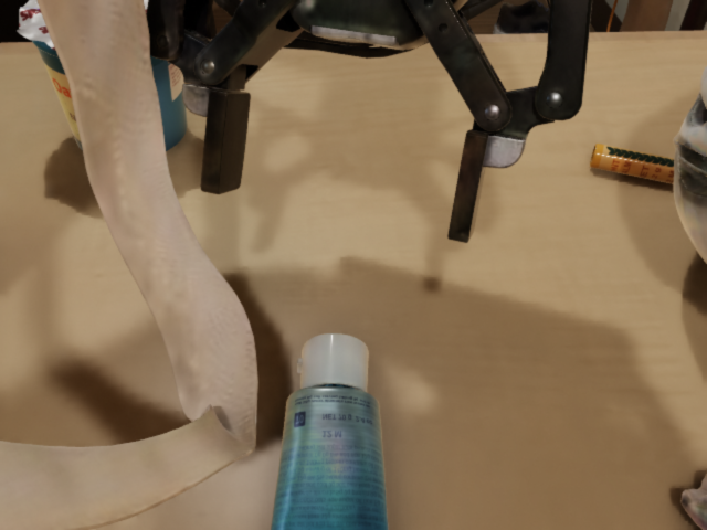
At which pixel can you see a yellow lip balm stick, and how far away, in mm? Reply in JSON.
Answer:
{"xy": [647, 167], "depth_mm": 442}

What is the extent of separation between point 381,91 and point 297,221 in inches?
6.02

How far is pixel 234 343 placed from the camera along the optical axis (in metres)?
0.219

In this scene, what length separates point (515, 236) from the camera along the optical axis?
0.412 m

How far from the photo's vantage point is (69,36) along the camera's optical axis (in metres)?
0.198

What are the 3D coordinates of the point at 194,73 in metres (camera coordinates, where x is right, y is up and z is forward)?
(-0.056, 0.067, 0.250)

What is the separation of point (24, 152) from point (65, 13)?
292mm

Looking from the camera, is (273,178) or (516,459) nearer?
(516,459)

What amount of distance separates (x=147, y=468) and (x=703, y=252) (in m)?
0.278

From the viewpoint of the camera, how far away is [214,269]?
0.231m

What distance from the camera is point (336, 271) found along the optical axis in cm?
38.9

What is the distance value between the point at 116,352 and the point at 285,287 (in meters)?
0.091

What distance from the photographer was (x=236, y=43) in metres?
0.243

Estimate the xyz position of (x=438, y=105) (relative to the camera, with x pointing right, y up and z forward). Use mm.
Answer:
(60, 114, 507)

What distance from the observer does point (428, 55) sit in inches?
21.90

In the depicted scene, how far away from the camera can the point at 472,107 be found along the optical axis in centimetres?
22.8

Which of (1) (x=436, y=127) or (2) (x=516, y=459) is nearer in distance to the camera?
(2) (x=516, y=459)

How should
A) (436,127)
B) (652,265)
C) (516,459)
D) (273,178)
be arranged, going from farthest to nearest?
(436,127) → (273,178) → (652,265) → (516,459)

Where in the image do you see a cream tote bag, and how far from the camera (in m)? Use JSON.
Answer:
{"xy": [128, 152], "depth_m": 0.224}
